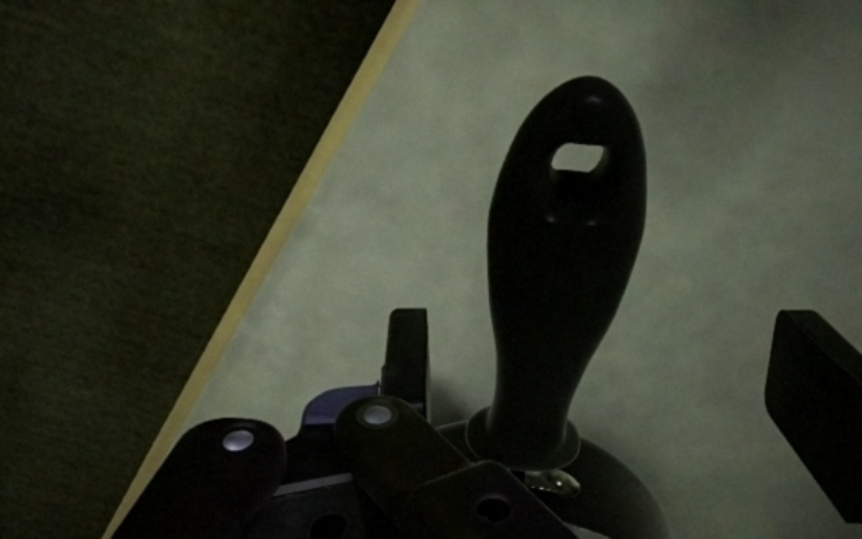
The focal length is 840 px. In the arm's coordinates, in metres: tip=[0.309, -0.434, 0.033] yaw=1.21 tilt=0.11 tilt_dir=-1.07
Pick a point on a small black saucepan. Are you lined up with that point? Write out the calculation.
Small black saucepan: at (550, 214)
Where the gripper would land: (581, 273)
Error right in the image ≈ -0.008 m
Error up in the image ≈ 0.016 m
Image right, in the arm's axes = (cos(yaw), sin(yaw)) = (cos(1.21), sin(1.21)) = (0.353, 0.936)
Image up, in the arm's axes = (-sin(yaw), cos(yaw)) = (-0.936, 0.353)
Move = error right * image right + error up * image up = -0.008 * (0.353, 0.936) + 0.016 * (-0.936, 0.353) = (-0.018, -0.002) m
New position = tip + move = (0.309, -0.434) + (-0.018, -0.002) = (0.291, -0.436) m
Distance to move = sqrt((-0.018)^2 + (-0.002)^2) = 0.018 m
Lined up (within 0.02 m)? 0.018 < 0.02, so yes
